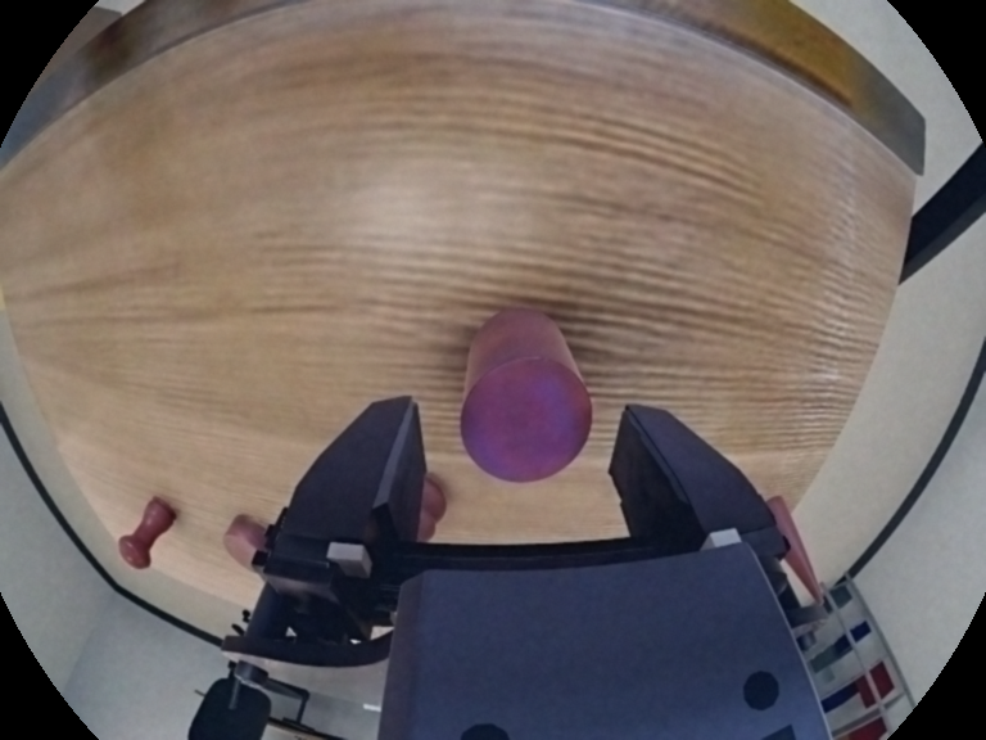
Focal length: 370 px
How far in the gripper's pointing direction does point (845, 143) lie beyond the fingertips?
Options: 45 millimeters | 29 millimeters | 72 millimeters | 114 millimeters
45 millimeters
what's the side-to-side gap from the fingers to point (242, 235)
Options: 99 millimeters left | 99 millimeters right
99 millimeters left
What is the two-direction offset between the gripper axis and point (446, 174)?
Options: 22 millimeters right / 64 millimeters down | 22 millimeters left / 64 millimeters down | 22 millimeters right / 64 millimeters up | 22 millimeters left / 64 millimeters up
22 millimeters left / 64 millimeters up
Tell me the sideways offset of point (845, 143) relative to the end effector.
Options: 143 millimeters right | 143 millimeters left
143 millimeters right
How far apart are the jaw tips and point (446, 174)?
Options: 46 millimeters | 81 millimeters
81 millimeters
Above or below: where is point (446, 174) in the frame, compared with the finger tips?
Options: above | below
above
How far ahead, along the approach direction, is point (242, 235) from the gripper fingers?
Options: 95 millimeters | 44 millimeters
44 millimeters
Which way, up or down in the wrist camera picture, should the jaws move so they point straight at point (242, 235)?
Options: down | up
up
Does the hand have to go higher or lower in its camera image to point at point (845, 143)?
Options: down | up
up
